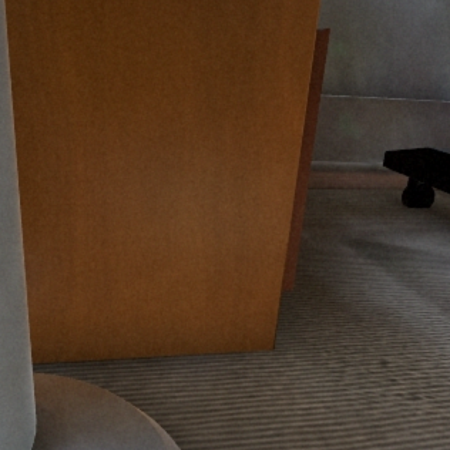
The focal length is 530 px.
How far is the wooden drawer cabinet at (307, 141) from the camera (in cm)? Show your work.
Real size ≈ 19.3 cm
Endpoints: (288, 290), (323, 28)
Apparent size = √((323 − 288)² + (290 − 28)²) = 264 px
Distance from the camera = focal length × real size / apparent size = 530 × 19.3 / 264 = 38.7 cm
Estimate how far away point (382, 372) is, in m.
0.432
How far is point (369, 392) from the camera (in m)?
0.404
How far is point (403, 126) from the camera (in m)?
1.284
